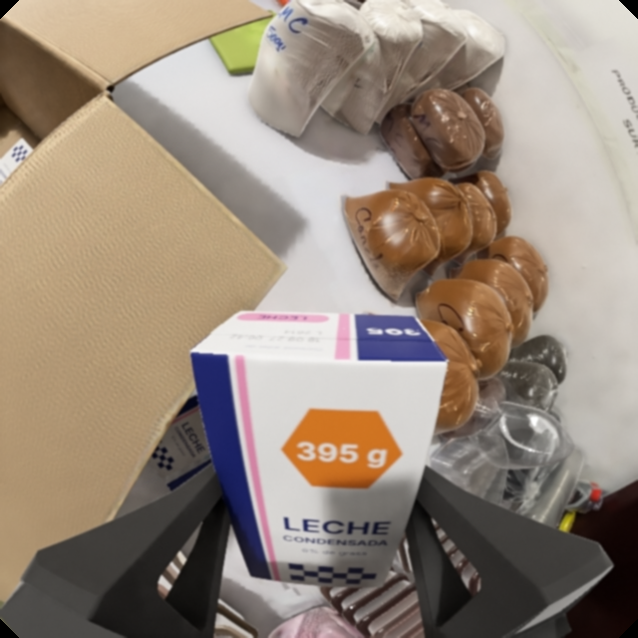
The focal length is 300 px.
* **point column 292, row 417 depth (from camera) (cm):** 7.0
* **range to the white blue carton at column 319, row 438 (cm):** 7.1
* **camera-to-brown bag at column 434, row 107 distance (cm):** 34.2
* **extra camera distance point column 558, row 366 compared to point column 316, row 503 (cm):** 38.9
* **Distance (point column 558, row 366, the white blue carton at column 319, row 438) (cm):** 62.7
